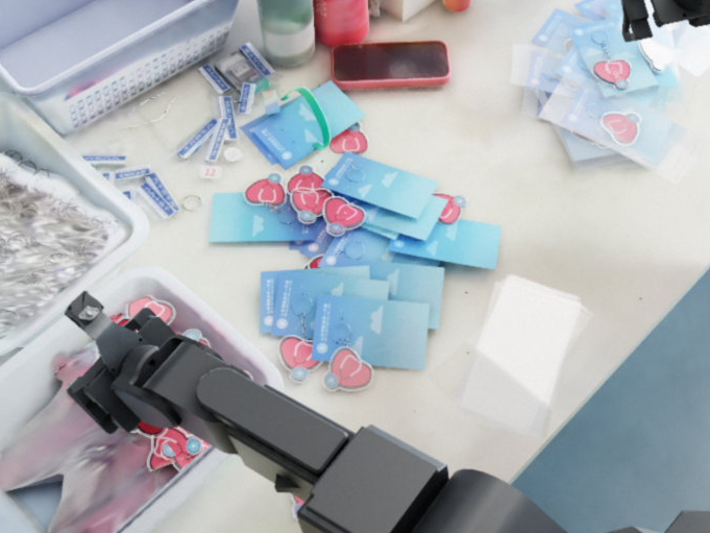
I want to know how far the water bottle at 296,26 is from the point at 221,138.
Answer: approx. 0.6 feet
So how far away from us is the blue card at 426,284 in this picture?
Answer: approx. 3.9 feet
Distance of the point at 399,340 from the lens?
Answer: approx. 3.8 feet
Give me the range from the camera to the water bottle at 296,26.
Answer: approx. 4.5 feet
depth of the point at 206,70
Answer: approx. 4.7 feet
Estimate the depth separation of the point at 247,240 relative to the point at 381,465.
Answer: approx. 1.5 feet
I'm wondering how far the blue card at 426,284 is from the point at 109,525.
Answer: approx. 1.5 feet
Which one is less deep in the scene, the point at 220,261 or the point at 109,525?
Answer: the point at 109,525
